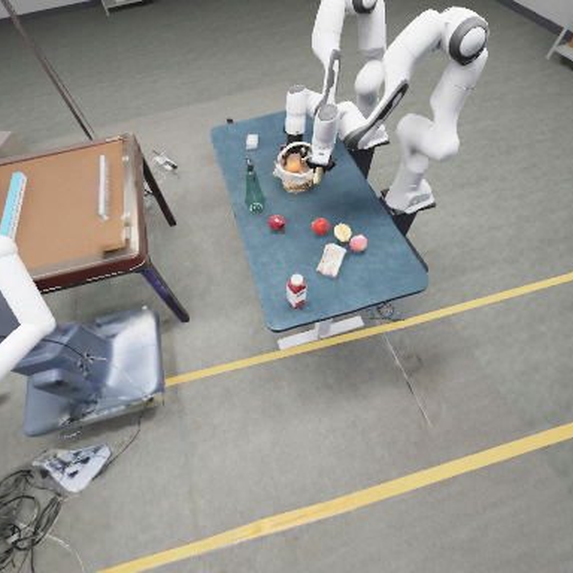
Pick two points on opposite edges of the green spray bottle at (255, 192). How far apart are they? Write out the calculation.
Physical size ≈ 19.5 cm
Edges: (255, 173), (255, 213)
Apparent size = 213 - 173 = 40 px
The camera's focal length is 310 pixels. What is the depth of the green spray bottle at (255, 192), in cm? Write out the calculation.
Distance = focal length * physical size / apparent size = 310 * 19.5 / 40 = 151.1 cm
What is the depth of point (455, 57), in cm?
93.4
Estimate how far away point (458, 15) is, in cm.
90.9
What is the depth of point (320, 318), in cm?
123.1
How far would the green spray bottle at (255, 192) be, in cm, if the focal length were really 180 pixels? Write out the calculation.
Distance = focal length * physical size / apparent size = 180 * 19.5 / 40 = 87.8 cm
